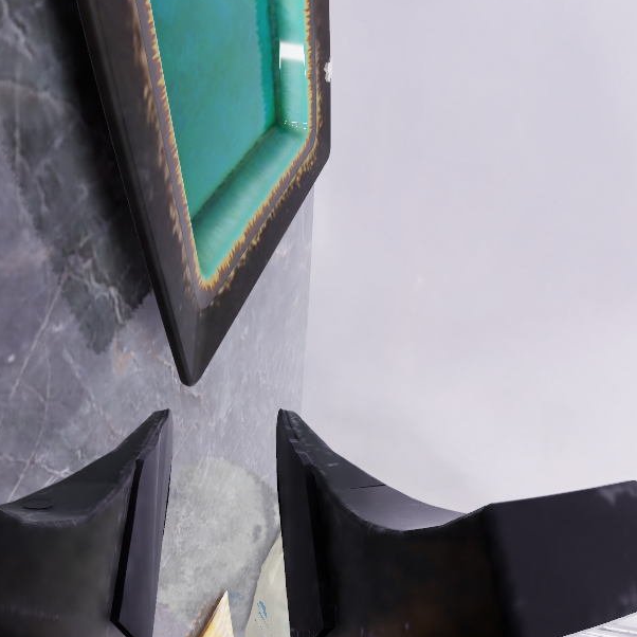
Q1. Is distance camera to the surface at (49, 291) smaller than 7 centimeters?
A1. no

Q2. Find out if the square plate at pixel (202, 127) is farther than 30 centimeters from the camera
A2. no

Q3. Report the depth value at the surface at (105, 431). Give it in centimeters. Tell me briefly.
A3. 20.2 centimeters, roughly.

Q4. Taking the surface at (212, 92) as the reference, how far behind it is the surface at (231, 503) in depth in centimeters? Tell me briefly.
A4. The surface at (231, 503) sits 23.4 centimeters further back.

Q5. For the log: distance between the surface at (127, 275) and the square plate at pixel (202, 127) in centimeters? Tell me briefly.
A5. The distance is about 7.2 centimeters.

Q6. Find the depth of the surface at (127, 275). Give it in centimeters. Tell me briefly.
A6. 19.1 centimeters from the camera.

